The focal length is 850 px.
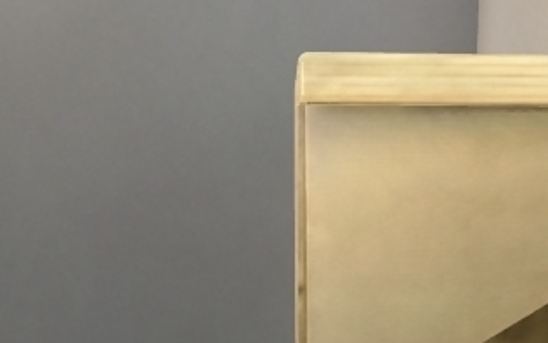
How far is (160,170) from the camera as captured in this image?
646 mm

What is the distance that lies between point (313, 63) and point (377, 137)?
0.076 ft

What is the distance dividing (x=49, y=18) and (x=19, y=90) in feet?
0.187

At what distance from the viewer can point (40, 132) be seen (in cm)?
64.2

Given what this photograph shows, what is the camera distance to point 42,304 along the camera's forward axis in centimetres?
66.6

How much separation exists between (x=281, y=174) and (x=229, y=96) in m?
0.070

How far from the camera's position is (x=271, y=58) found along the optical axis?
0.629 meters

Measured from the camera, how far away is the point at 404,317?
17.6 cm

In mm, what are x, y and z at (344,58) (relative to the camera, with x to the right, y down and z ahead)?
(14, -22, 161)

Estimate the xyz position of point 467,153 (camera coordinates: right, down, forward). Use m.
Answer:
(0.040, -0.004, 0.174)

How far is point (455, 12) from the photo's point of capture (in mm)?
621

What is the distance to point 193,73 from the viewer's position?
0.632 meters

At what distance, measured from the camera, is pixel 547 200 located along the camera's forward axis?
0.569 feet

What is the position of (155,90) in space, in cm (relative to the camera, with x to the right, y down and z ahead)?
(-8.5, -5.9, 63.5)

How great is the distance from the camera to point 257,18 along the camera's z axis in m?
0.624
